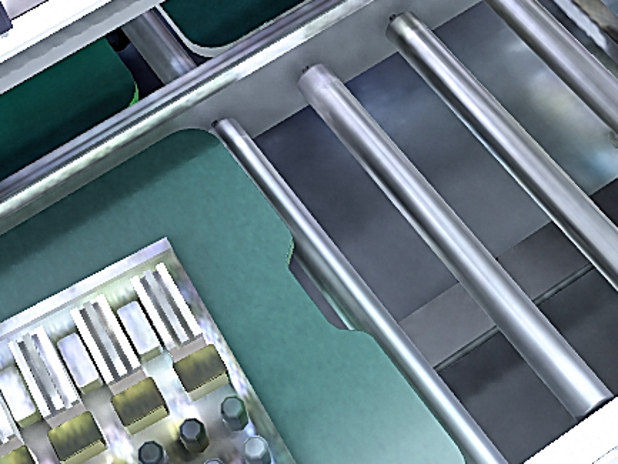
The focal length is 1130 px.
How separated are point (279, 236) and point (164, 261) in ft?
0.357

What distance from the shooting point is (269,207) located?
1.070 metres

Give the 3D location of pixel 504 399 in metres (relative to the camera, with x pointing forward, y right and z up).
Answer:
(1.763, 0.304, -0.260)

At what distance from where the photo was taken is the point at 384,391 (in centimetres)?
97.8

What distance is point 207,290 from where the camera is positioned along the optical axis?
1.033 meters

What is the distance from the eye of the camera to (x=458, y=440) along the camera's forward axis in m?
0.972

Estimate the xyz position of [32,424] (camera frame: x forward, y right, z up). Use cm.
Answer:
(96.7, -23.8, -16.6)

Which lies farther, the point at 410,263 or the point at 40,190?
the point at 410,263

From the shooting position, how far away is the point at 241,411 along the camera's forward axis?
0.927 metres

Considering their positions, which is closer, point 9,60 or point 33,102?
point 9,60

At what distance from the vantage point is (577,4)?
1.832m

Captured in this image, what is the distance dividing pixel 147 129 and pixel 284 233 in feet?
0.588

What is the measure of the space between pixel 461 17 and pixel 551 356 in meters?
1.221

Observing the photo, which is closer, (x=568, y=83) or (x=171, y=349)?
(x=171, y=349)

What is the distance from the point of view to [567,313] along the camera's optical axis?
1824 millimetres

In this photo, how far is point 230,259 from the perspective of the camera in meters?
1.047

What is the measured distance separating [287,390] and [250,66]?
34.4 centimetres
